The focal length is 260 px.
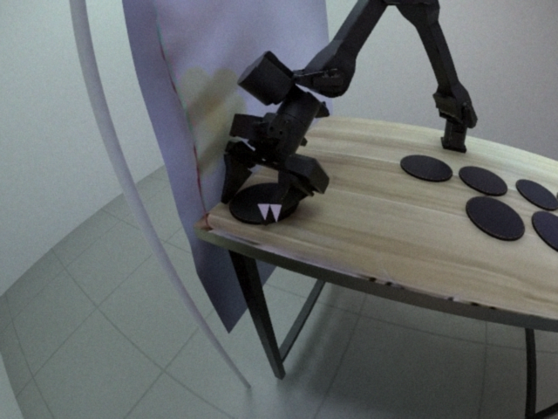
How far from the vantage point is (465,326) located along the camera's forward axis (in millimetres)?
822

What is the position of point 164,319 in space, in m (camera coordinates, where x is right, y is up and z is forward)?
(-0.535, -0.511, 1.048)

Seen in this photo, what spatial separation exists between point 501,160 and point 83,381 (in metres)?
1.715

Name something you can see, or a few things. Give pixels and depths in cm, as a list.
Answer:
- black round coaster [534,191]: 33.4 cm

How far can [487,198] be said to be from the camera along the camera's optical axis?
13.28 inches

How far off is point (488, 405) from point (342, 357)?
2.114 feet

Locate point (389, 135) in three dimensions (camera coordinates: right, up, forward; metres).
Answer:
(0.282, 0.188, 0.600)

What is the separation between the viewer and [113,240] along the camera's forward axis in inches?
61.76

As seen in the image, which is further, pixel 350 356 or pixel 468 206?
pixel 350 356

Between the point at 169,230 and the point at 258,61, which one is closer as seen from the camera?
the point at 258,61

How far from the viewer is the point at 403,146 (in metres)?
0.541

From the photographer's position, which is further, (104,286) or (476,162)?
(104,286)

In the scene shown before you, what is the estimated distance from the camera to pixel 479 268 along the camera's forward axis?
24.1 cm

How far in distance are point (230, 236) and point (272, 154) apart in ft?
0.441

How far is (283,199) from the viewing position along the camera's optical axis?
0.341m

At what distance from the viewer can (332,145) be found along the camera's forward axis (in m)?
0.569

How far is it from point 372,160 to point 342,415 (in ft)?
2.665

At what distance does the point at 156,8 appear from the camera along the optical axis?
21.6 centimetres
